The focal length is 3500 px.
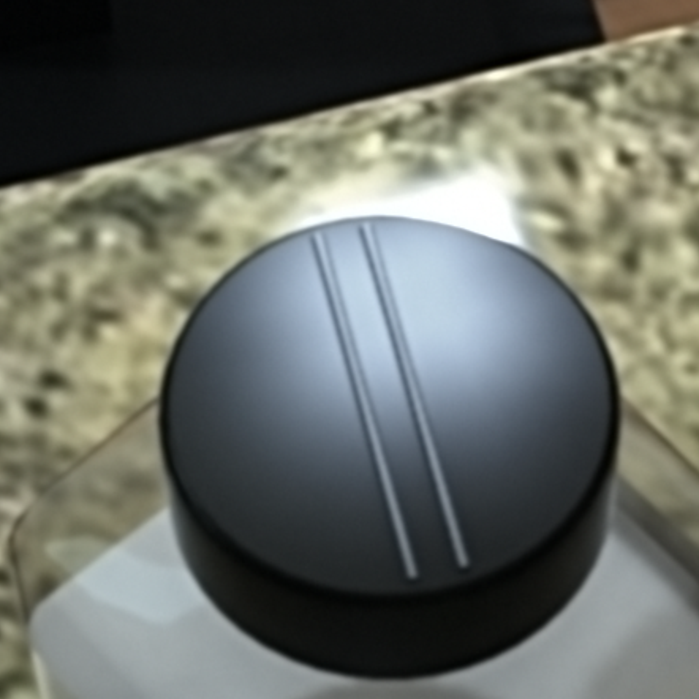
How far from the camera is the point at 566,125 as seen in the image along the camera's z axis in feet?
2.074

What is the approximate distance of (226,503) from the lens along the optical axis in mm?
406

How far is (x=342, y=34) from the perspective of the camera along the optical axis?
151.0 centimetres

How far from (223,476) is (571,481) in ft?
0.133

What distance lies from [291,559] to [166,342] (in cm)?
21.0

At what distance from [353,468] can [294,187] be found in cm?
22.2

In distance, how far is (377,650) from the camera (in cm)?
40.9

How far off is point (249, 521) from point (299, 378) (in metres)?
0.020

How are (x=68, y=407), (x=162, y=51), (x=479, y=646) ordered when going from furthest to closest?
(x=162, y=51)
(x=68, y=407)
(x=479, y=646)

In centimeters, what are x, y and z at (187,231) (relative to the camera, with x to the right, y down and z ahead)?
(-2.9, -2.1, 62.2)

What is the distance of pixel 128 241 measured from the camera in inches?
24.44

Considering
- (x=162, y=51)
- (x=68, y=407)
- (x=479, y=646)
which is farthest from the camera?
(x=162, y=51)

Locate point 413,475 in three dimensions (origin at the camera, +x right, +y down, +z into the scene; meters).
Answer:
(0.007, 0.015, 0.408)

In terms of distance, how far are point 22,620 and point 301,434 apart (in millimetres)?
180

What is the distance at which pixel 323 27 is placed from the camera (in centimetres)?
151.2

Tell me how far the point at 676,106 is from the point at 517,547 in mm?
244

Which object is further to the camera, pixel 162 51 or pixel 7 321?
pixel 162 51

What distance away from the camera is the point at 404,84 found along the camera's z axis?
1494 millimetres

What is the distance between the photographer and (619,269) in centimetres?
61.5

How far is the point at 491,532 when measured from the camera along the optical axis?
40.4cm

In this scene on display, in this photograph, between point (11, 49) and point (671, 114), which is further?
point (11, 49)

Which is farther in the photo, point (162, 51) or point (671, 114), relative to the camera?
point (162, 51)

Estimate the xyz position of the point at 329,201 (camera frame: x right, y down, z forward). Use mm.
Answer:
(-4, -26, 624)
